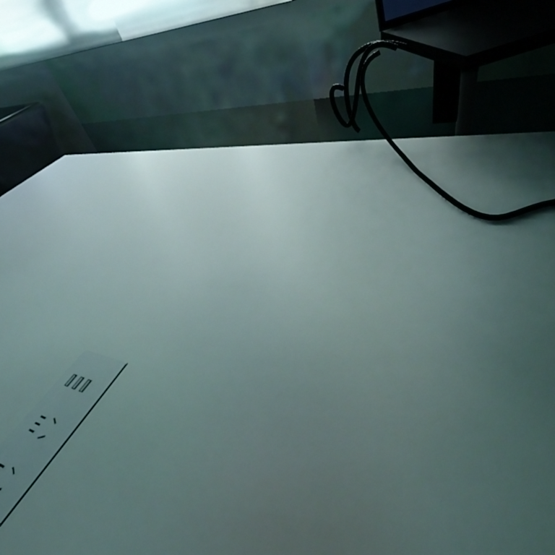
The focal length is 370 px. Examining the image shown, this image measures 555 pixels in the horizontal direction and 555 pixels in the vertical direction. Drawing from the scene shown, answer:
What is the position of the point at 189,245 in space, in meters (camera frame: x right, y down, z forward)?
(-0.113, -0.041, 0.474)

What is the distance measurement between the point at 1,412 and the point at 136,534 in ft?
0.651

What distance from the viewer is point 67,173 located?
2.619 feet

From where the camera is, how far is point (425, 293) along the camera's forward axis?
326 mm

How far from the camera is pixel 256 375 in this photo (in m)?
0.304

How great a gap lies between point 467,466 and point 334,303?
16.3 cm

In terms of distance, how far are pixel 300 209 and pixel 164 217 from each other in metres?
0.212

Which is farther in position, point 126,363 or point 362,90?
point 362,90

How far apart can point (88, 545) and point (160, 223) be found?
0.392 metres

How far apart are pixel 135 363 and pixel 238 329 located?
0.336ft

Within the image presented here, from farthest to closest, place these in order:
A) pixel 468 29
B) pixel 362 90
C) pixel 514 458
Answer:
pixel 362 90 > pixel 468 29 > pixel 514 458

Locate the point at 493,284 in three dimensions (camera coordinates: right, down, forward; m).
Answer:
(0.185, 0.006, 0.315)

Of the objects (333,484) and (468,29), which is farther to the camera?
(468,29)

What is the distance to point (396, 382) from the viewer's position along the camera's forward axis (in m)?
0.271

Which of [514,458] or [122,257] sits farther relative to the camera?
[122,257]

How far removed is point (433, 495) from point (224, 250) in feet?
1.057

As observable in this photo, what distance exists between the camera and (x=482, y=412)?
241mm

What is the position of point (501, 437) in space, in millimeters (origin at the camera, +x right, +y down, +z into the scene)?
(139, 99, 228)

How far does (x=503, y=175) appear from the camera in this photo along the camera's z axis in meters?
0.425

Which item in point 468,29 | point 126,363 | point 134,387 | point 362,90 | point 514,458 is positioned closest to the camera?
point 514,458

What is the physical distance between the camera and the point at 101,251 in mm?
515

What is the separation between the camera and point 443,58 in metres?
0.417

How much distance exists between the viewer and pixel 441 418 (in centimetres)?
24.5
